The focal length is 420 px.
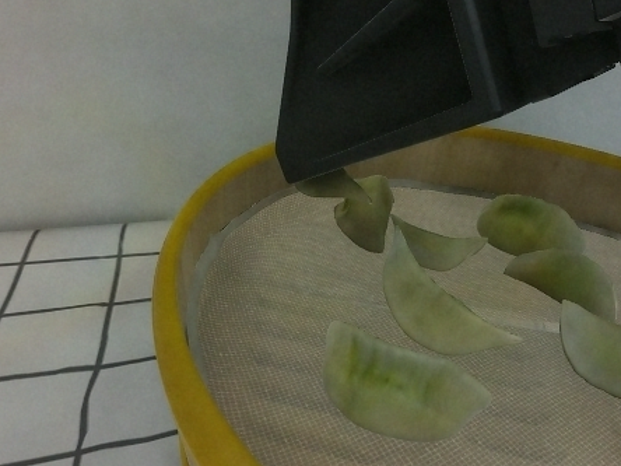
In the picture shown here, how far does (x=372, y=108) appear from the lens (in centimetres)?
10.1

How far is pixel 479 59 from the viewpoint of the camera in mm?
64

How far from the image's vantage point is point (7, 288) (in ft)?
0.713

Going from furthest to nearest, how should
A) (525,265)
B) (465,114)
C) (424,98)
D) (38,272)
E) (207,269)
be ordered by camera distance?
(38,272), (525,265), (207,269), (424,98), (465,114)

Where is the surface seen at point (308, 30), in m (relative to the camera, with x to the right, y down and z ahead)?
(0.000, -0.050, 0.107)

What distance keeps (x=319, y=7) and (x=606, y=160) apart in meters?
0.203

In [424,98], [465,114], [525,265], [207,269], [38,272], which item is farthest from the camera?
[38,272]

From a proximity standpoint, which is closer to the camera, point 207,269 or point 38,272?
point 207,269

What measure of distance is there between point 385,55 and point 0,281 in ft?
0.734

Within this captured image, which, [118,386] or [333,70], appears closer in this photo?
[333,70]

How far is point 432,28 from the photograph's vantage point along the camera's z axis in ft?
0.277

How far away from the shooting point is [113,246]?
0.817ft

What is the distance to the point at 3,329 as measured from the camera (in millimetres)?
195

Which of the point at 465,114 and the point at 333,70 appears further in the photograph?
the point at 333,70

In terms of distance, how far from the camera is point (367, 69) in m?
0.099

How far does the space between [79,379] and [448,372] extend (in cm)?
14.7

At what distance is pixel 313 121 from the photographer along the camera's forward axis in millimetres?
116

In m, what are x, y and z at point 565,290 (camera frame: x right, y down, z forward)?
(0.115, 0.026, 0.179)

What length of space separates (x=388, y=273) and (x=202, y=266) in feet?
0.235

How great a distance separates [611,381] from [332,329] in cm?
10.3

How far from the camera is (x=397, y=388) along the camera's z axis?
0.117 m

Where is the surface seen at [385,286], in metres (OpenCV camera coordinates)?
(0.030, 0.021, 0.160)

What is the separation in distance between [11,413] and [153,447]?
0.185 feet
